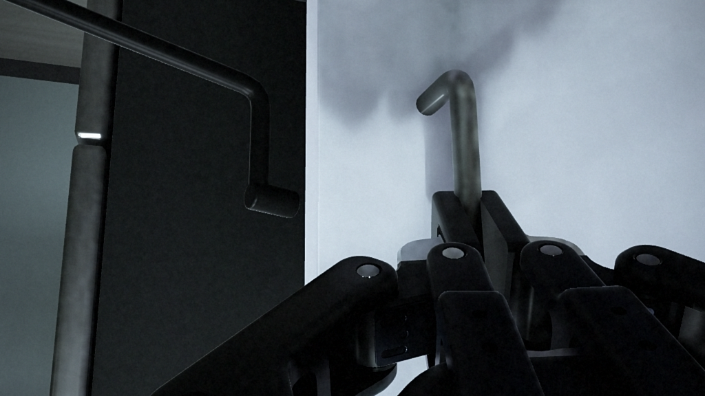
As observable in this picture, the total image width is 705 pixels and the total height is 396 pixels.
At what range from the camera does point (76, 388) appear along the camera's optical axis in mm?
883

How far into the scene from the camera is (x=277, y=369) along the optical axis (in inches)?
3.58

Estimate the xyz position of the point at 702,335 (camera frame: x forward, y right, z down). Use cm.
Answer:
(11.8, 7.2, 2.8)

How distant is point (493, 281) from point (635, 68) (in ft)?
0.422

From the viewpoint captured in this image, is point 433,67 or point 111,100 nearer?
point 433,67

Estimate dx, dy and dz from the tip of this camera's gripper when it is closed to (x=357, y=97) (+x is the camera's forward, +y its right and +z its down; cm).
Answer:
(1.7, -3.1, -3.9)

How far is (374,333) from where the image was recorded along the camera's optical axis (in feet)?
0.387

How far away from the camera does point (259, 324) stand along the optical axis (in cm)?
10.2

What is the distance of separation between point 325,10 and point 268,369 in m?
0.135

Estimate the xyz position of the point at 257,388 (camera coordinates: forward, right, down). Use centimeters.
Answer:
(8.7, -1.4, 2.9)

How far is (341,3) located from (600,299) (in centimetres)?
13.4

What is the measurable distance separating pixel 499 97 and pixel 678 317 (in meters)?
0.102

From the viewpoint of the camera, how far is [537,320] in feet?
0.415

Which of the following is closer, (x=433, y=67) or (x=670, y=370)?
(x=670, y=370)

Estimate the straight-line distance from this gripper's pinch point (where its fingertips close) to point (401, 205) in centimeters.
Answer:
2.2

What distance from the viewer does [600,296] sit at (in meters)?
0.099

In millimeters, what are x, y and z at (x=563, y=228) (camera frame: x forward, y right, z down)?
(199, 73, 11)

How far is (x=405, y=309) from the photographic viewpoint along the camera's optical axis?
118 millimetres

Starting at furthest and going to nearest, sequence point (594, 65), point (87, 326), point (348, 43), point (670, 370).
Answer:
point (87, 326), point (594, 65), point (348, 43), point (670, 370)

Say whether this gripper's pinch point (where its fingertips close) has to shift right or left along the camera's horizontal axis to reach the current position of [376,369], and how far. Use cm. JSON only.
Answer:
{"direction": "left", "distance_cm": 2.7}

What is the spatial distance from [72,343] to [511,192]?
883 millimetres

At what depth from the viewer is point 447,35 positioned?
0.202 m

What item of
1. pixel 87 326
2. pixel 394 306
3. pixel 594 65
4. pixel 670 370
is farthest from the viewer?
pixel 87 326

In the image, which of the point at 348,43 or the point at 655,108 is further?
the point at 655,108

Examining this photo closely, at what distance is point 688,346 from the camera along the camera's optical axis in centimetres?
12.1

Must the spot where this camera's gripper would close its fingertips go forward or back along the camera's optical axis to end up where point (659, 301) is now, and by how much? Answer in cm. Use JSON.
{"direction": "back", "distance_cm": 5.4}
